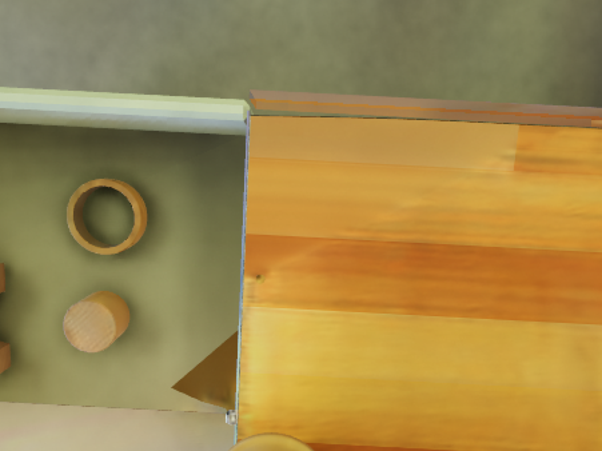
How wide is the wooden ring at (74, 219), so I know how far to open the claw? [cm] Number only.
4.2
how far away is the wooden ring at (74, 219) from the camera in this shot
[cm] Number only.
32.6
